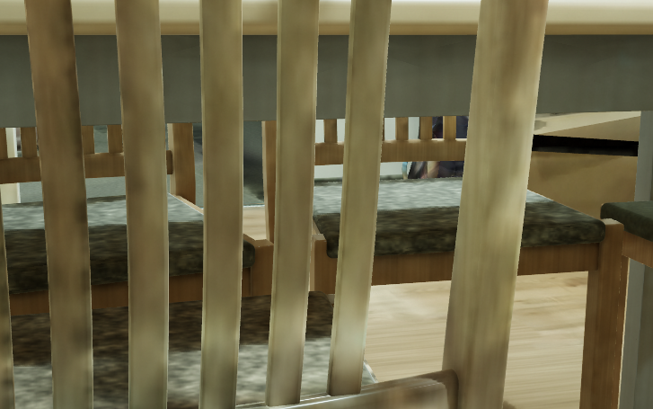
<question>In this picture, how far from the camera is the surface at column 339, row 259?</question>
<answer>Roughly 0.6m.</answer>
<question>What's the distance to the surface at column 424, row 234 from the camera position?</question>
<answer>About 1.4m.</answer>
<question>Is it the surface at column 172, row 214 or the surface at column 423, row 344 that's farther from the camera?</question>
<answer>I think the surface at column 423, row 344.</answer>
<question>Can you tell if the surface at column 399, row 289 is closer to the camera than the surface at column 612, row 231? Yes or no?</question>
<answer>No</answer>
